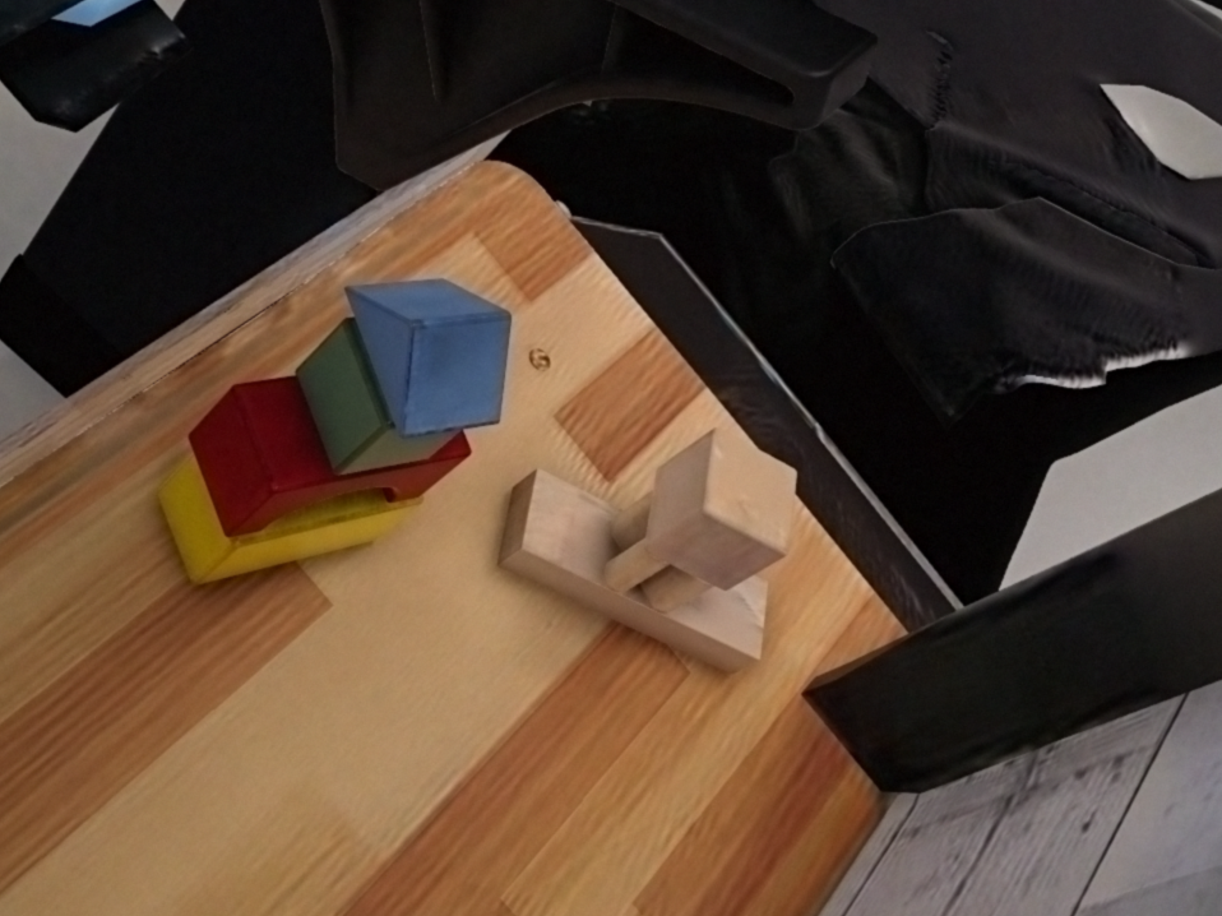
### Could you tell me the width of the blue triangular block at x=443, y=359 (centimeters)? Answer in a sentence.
In reality, the blue triangular block at x=443, y=359 is 3.3 cm wide.

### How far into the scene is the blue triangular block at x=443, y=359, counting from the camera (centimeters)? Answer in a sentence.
The depth of the blue triangular block at x=443, y=359 is 40.8 cm.

